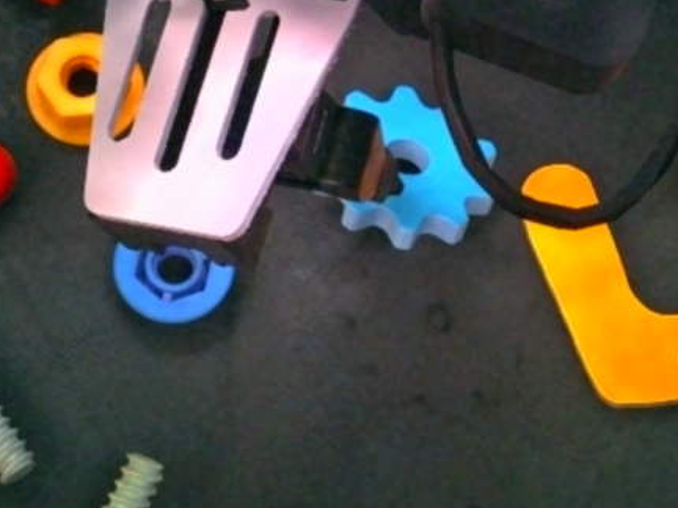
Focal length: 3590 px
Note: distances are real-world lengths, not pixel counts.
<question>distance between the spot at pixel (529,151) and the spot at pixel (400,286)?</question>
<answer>Roughly 5.5 cm.</answer>
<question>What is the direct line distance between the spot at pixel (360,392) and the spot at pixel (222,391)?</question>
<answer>Roughly 3.9 cm in a straight line.</answer>
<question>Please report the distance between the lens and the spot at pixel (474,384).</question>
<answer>The camera is 102.1 cm from the spot at pixel (474,384).</answer>
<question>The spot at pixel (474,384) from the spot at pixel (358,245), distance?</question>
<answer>I get 5.3 cm.</answer>
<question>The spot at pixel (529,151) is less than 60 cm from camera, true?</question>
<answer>no</answer>
